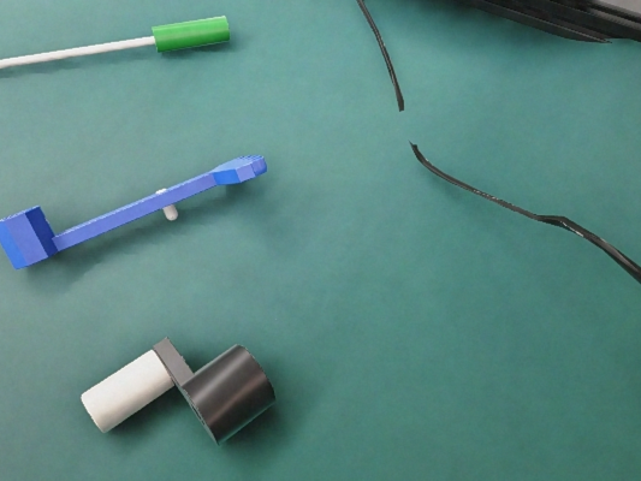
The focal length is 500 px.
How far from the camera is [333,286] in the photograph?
0.676ft

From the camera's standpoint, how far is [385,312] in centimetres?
20.2

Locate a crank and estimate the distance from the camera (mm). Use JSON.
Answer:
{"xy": [230, 404], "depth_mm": 154}

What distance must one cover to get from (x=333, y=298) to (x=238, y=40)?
0.596 ft

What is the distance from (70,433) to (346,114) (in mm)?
195

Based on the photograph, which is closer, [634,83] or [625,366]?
[625,366]

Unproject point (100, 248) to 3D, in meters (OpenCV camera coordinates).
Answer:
(-0.093, 0.003, 0.207)

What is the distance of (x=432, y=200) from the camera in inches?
9.37

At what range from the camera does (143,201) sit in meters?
0.203

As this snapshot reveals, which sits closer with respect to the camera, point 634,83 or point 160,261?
point 160,261

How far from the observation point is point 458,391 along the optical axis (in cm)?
18.6

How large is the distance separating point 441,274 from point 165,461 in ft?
0.424

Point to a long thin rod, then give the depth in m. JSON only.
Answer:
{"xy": [182, 35], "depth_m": 0.278}

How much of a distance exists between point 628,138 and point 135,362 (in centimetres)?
27.0

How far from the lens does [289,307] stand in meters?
0.199

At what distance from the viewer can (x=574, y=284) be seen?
217mm

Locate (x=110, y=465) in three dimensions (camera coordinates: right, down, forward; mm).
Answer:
(-69, 74, 160)

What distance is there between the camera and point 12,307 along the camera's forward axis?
0.617 ft

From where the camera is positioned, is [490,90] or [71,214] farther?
[490,90]
